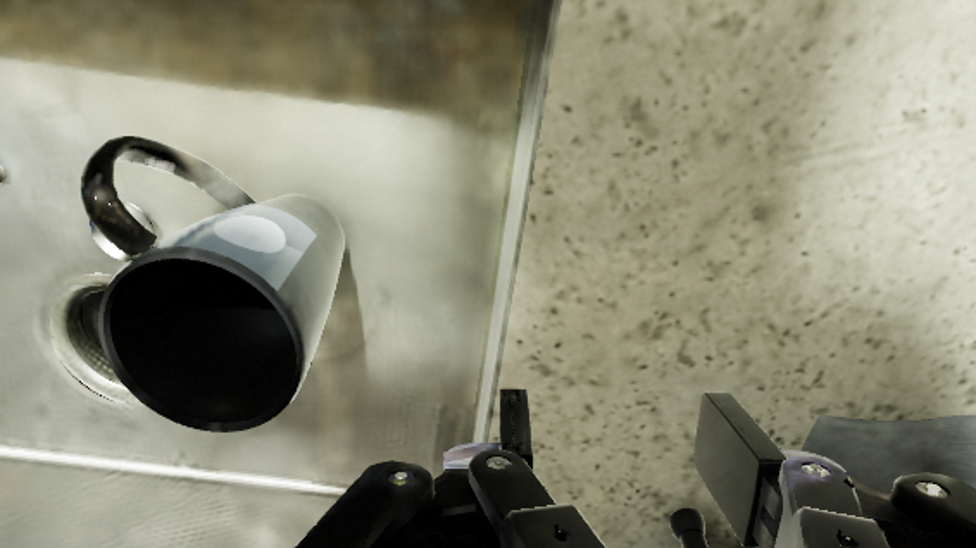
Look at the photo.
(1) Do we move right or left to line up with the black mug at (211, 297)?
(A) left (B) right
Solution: (A)
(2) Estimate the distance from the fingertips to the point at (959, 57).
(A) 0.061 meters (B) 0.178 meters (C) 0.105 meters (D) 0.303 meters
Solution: (B)
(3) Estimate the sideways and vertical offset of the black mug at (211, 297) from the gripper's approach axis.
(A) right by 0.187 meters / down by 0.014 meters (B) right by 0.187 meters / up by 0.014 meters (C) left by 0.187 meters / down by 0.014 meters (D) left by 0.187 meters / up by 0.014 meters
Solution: (C)
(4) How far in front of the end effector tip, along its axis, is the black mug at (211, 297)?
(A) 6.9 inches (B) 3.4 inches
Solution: (A)
